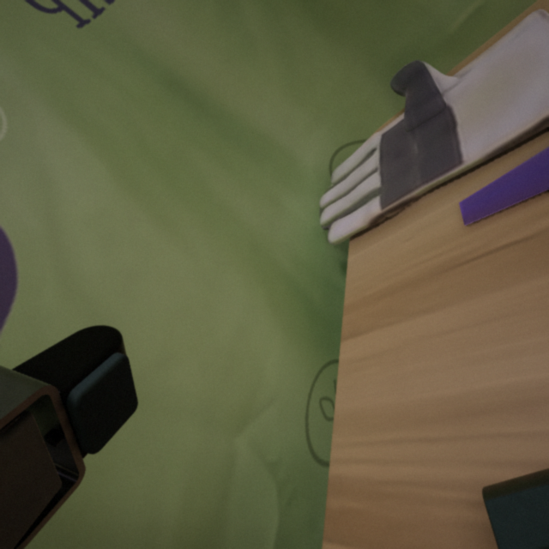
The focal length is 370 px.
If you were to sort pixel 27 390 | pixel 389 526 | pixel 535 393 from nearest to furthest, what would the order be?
pixel 27 390 → pixel 535 393 → pixel 389 526

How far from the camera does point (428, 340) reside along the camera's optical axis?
247 mm

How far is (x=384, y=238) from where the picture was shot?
13.32 inches

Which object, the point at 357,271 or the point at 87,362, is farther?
the point at 357,271

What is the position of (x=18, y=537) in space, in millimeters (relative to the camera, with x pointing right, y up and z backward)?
(-55, -57, -79)

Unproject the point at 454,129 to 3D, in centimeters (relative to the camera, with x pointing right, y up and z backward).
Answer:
(15.1, 12.2, -31.0)

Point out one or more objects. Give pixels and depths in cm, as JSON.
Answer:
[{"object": "purple bouquet sleeve", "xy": [530, 181], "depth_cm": 23.7}]

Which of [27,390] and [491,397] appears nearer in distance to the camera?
[27,390]

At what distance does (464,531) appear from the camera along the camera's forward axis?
17.8 centimetres

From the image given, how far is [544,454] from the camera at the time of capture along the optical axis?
168mm

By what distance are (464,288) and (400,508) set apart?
0.455ft

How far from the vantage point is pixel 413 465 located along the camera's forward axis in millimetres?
215

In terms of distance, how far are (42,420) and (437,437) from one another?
0.201m

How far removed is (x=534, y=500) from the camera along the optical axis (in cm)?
11.6

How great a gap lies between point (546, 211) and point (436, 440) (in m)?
0.152

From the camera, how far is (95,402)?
0.091 meters

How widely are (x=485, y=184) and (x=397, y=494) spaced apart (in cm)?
21.9

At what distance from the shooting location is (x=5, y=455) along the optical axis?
7.3cm
